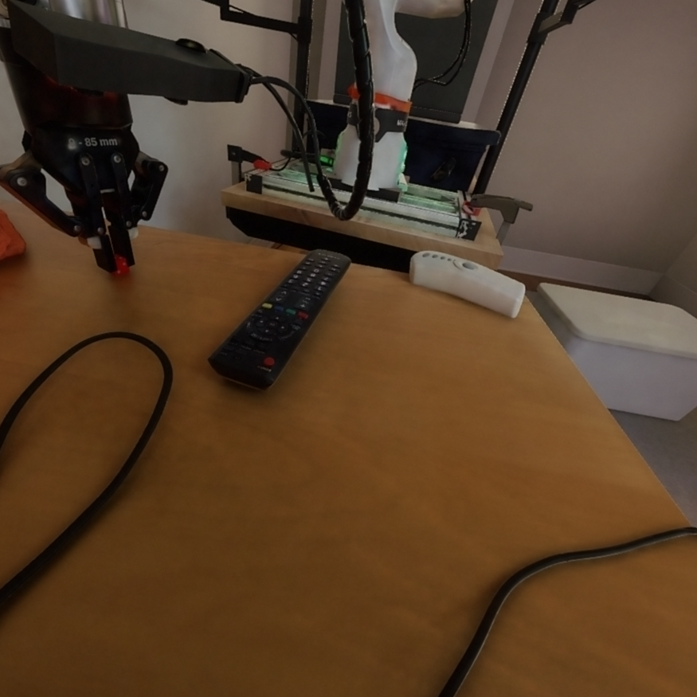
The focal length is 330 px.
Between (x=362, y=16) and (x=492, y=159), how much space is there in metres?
0.90

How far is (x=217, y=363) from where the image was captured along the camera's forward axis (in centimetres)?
21.8

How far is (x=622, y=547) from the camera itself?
0.19 m

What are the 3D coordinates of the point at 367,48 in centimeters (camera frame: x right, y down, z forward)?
(1.0, -17.2, 17.7)

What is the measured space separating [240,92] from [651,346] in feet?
5.15

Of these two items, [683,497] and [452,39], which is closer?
[452,39]

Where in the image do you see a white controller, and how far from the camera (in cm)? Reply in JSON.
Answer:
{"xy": [456, 276], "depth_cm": 38.3}

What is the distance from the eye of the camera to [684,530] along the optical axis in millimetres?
206

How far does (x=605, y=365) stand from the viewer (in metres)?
1.35

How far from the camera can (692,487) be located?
49.66 inches

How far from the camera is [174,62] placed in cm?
19.0

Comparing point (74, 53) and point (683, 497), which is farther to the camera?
point (683, 497)

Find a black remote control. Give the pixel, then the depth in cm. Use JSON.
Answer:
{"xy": [274, 331], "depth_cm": 24.9}

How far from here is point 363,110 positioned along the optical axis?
0.19m

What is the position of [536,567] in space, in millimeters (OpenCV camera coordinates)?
(90, 105, 176)

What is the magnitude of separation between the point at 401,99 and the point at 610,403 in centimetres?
150.2

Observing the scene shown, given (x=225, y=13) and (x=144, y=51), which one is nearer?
(x=144, y=51)

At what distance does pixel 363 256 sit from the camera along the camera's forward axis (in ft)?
2.33

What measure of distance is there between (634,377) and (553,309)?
0.39 metres
